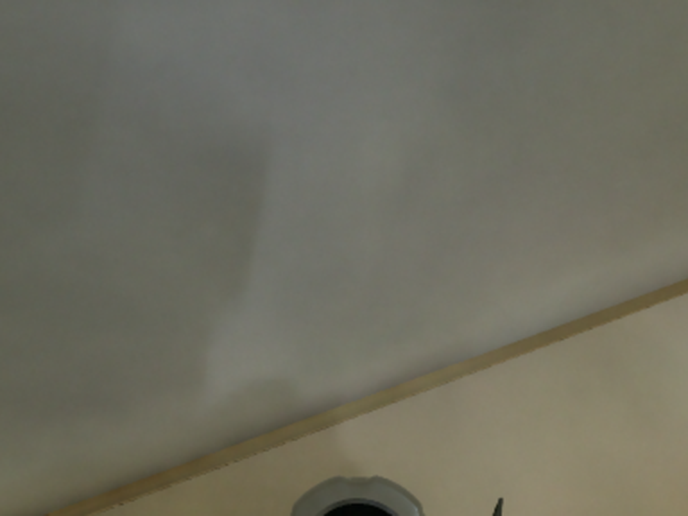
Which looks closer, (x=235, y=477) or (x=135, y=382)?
(x=135, y=382)

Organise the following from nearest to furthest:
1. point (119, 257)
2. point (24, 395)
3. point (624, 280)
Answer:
1. point (119, 257)
2. point (24, 395)
3. point (624, 280)

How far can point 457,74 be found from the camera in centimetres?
6.0

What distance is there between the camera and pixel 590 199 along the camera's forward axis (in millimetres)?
103

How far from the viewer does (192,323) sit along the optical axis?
0.092 meters

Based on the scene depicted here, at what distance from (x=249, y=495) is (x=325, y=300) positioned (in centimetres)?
10.5

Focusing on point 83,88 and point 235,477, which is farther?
point 235,477

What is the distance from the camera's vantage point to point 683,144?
95mm

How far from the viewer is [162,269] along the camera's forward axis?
7.5 cm

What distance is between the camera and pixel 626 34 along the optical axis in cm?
6.3

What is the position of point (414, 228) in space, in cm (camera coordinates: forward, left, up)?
(8.9, -1.3, 0.5)

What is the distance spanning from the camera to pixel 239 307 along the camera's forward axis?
0.092 metres

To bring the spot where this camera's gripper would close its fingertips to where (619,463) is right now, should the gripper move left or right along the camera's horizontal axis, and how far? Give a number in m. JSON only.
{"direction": "right", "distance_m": 0.097}

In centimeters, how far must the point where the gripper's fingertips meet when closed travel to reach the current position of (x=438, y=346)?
7.7

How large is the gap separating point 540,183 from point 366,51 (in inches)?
2.03

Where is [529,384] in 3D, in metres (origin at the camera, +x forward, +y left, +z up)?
(0.184, -0.072, -0.049)

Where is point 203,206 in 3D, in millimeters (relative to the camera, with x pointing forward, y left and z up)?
(66, 19, 7)

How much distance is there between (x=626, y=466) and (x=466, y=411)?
5.9cm

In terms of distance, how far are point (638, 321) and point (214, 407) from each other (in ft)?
0.554

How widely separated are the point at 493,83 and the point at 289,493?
155mm

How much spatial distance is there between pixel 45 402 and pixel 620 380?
18.7 centimetres

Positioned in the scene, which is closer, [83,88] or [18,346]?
[83,88]

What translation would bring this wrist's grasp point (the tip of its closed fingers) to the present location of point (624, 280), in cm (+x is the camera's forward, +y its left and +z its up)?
(7.6, -9.9, 4.7)

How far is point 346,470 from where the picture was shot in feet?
0.567

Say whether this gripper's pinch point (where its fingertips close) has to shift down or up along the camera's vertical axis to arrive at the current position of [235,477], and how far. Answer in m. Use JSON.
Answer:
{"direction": "down", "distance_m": 0.022}

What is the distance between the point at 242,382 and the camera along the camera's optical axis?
127mm

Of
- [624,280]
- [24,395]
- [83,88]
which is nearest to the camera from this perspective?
[83,88]
